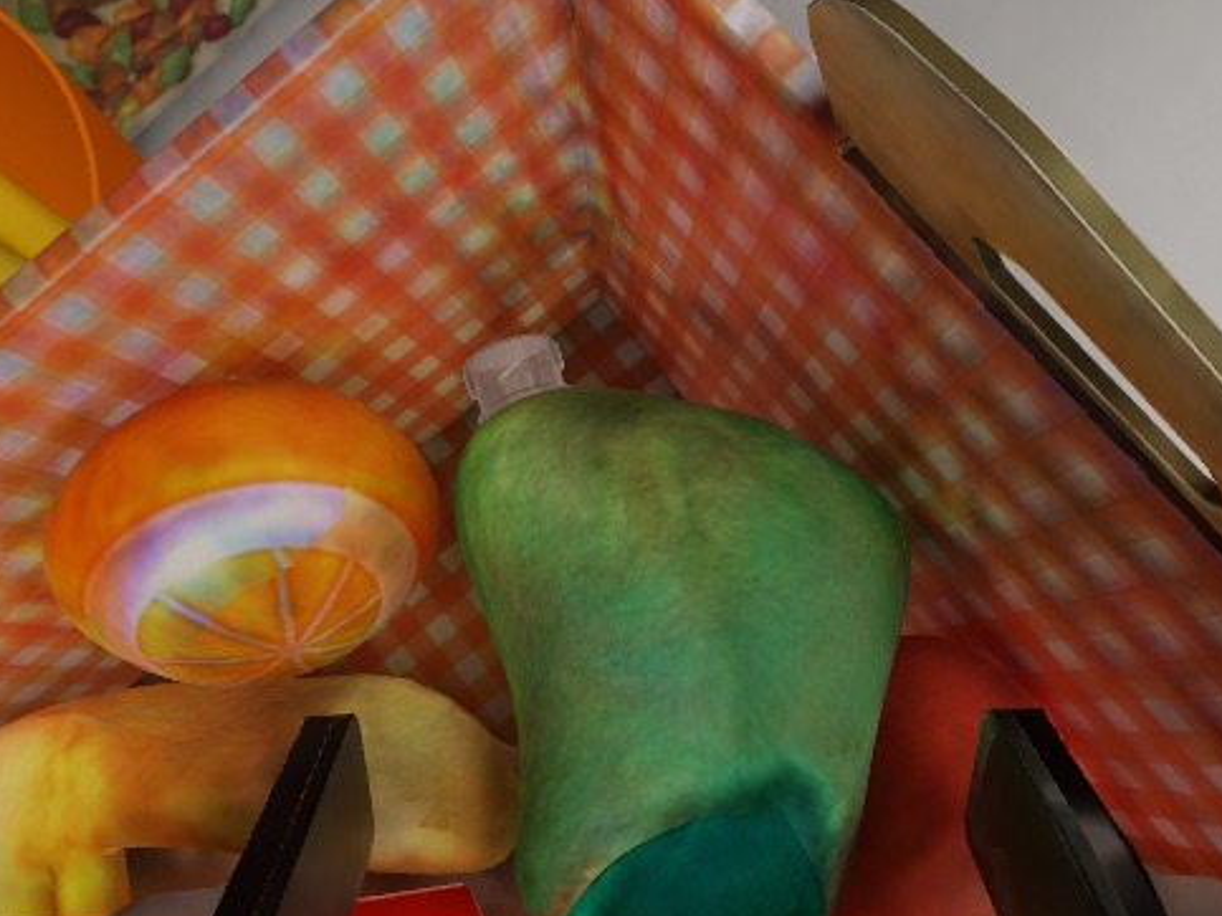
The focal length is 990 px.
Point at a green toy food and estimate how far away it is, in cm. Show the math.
Pixel: (686, 616)
Edges: (521, 773), (880, 712)
Size in the image = √((880 − 521)² + (773 − 712)²) = 364 px
Physical size ≈ 4.7 cm
Distance from the camera = focal length × physical size / size in the image = 990 × 4.7 / 364 = 12.8 cm
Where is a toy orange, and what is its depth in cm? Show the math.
Pixel: (153, 560)
Edges: (68, 619), (414, 446)
Size in the image = √((414 − 68)² + (619 − 446)²) = 387 px
Physical size ≈ 5.3 cm
Distance from the camera = focal length × physical size / size in the image = 990 × 5.3 / 387 = 13.6 cm
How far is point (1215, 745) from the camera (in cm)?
12.1
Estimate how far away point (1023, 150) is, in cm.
6.4
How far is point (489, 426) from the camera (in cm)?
14.0
